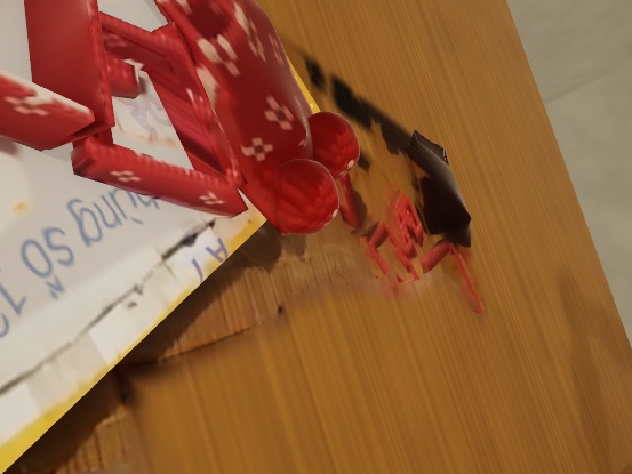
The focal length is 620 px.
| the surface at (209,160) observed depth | 35.6cm |
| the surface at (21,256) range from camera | 26.3cm |
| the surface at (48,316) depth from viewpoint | 26.3cm |
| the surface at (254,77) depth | 39.8cm |
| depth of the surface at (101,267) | 29.2cm |
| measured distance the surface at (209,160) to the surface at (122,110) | 5.4cm |
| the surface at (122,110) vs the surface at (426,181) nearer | the surface at (122,110) |
